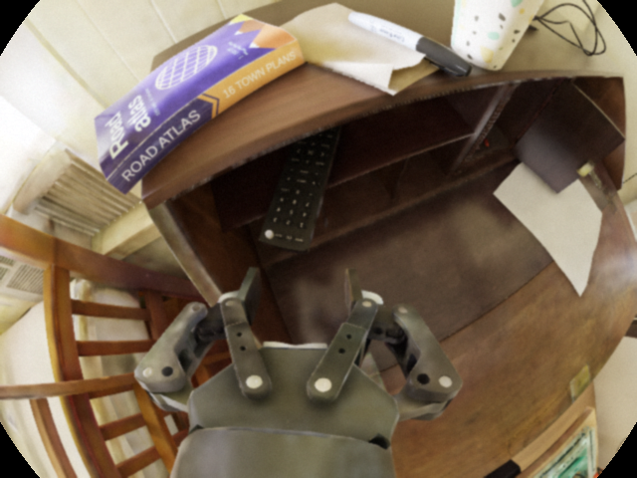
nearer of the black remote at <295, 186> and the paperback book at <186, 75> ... paperback book
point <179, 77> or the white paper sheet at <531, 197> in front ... point <179, 77>
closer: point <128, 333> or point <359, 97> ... point <359, 97>
